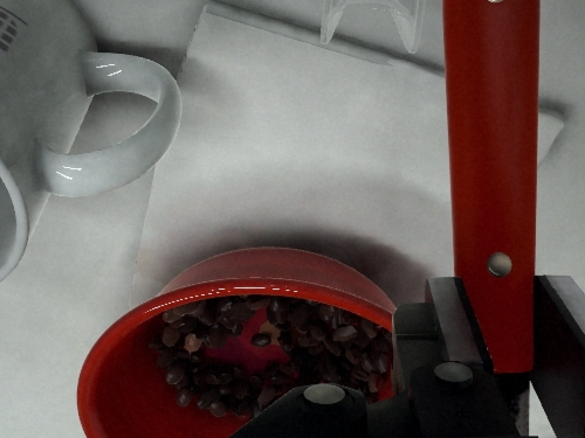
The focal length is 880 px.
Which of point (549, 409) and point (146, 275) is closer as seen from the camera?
point (549, 409)

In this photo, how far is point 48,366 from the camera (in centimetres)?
45.3

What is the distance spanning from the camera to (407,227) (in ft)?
1.233

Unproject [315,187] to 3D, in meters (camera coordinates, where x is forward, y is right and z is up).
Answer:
(0.366, 0.009, 0.013)

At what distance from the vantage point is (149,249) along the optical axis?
393 mm

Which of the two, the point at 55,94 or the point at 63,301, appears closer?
the point at 55,94

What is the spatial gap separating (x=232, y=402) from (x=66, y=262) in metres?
0.111

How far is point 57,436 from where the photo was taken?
0.490m

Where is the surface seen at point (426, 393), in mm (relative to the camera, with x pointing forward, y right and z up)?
(119, 18, -24)

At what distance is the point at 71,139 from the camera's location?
0.312 m

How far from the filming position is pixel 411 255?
1.265 feet

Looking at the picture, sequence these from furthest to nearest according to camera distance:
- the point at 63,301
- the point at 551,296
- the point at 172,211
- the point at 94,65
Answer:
the point at 63,301, the point at 172,211, the point at 94,65, the point at 551,296

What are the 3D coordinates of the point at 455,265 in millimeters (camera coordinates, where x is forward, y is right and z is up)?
(165, 31, -9)

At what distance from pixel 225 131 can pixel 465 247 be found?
0.202 m

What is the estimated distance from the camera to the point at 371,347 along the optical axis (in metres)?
0.412

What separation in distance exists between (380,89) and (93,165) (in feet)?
0.391

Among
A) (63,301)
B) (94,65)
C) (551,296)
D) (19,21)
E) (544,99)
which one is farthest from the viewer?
(63,301)

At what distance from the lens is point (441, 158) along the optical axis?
0.352m

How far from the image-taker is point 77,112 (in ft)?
1.027

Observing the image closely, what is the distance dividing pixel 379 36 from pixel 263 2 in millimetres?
44

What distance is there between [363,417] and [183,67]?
0.787 feet

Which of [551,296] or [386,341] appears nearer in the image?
[551,296]

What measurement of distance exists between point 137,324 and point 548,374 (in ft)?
0.701
